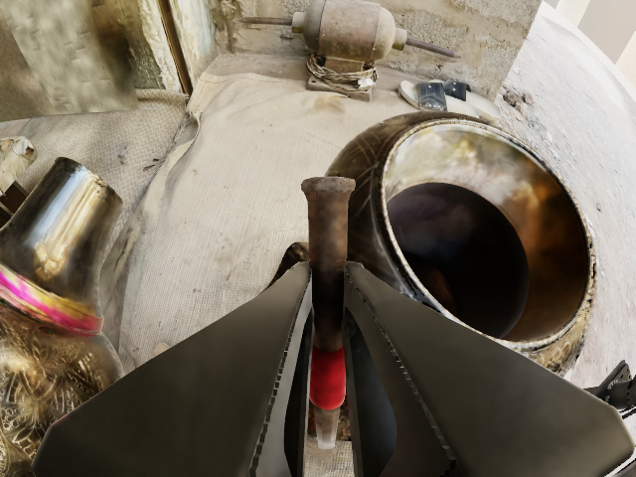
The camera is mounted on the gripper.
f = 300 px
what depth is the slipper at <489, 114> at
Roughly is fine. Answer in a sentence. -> I'd estimate 70 cm.
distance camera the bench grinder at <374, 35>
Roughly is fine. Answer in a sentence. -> It's roughly 53 cm from the lens.
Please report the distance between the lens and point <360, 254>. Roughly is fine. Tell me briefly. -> Roughly 12 cm from the viewpoint.
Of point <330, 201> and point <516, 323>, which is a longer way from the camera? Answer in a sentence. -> Point <516, 323> is the more distant one.
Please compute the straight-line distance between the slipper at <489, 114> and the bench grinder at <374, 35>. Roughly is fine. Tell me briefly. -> roughly 41 cm
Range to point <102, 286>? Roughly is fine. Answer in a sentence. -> It's roughly 46 cm from the lens.
